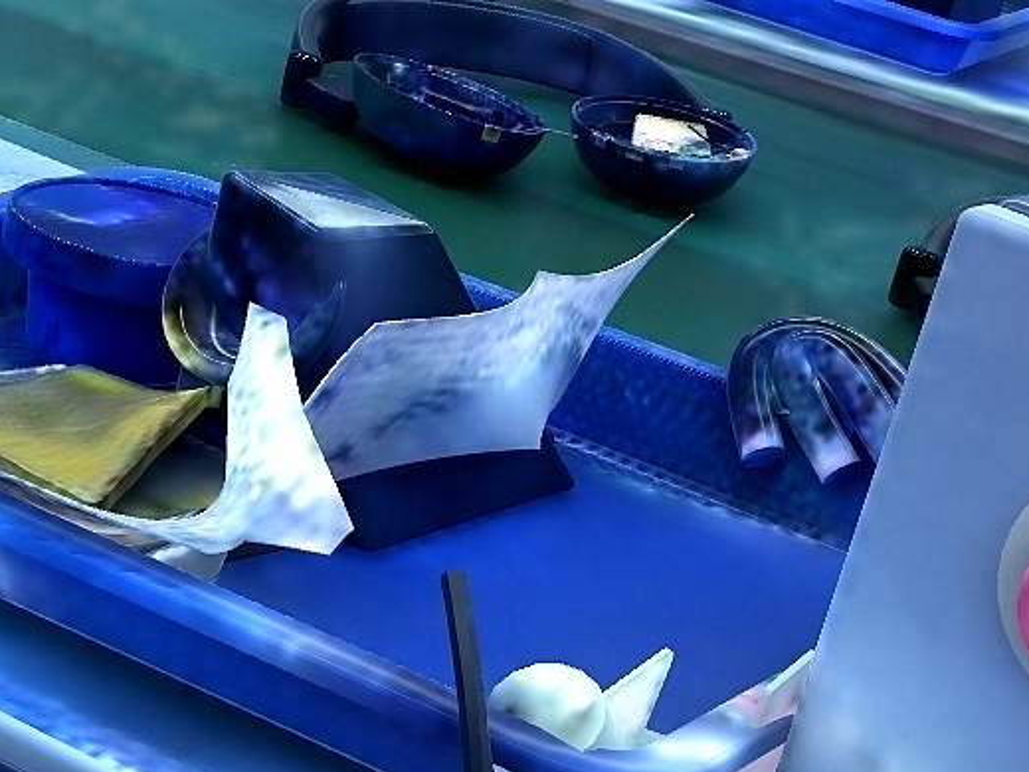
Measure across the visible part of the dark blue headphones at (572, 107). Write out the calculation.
True span ≈ 17.0 cm
Opposite edges: (291, 51), (755, 144)
Span in pixels = sqrt((755 - 291)^2 + (144 - 51)^2) = 473 px
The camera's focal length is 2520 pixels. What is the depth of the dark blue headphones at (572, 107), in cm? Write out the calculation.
Depth = focal length * true span / span in pixels = 2520 * 17.0 / 473 = 90.6 cm
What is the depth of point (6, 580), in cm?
50.0
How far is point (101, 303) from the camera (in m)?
0.614
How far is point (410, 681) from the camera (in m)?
0.448
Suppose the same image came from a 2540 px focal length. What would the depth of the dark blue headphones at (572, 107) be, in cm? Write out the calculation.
Depth = focal length * true span / span in pixels = 2540 * 17.0 / 473 = 91.3 cm
